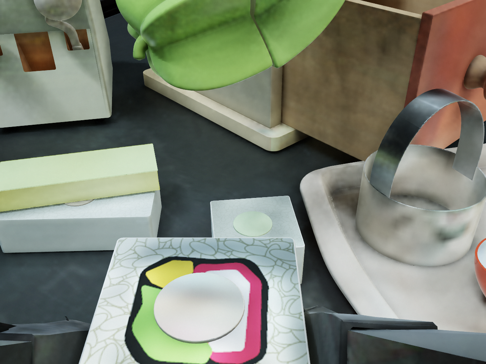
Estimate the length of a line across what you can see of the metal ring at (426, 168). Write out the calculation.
Real size: about 7.9 cm
Edge pixels: (412, 264), (439, 88)
Size in pixels = sqrt((439 - 412)^2 + (264 - 88)^2) = 178 px
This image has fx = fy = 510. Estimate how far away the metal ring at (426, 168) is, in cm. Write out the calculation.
Distance = focal length * real size / size in pixels = 510 * 7.9 / 178 = 22.6 cm
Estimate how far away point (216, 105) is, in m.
0.350
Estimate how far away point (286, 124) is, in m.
0.325
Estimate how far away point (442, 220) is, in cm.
21.7
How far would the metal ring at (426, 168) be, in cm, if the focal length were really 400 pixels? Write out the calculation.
Distance = focal length * real size / size in pixels = 400 * 7.9 / 178 = 17.8 cm
